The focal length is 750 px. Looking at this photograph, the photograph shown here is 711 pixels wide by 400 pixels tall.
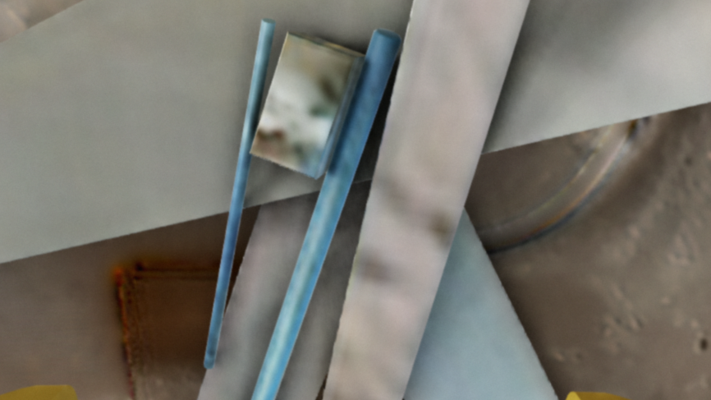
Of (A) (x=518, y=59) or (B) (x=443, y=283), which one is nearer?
(A) (x=518, y=59)

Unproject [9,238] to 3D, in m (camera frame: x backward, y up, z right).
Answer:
(-0.233, -0.012, -0.109)

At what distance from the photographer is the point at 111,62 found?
8.46 inches

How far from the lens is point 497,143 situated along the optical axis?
20.0 cm

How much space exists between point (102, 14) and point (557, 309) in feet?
0.626

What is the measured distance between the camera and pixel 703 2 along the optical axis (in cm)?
18.5

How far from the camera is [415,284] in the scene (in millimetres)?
220

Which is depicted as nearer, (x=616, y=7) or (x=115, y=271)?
(x=616, y=7)

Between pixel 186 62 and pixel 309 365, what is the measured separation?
106mm

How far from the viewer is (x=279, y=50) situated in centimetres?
20.6

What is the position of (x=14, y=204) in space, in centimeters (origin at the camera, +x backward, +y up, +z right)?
(-23.0, -0.2, -10.6)

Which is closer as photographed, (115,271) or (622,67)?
(622,67)

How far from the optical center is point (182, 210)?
0.220m

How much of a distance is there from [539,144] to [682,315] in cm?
8.8

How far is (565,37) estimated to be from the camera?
192 millimetres

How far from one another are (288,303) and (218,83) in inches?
2.65

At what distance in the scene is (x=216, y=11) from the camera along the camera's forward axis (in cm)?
20.7
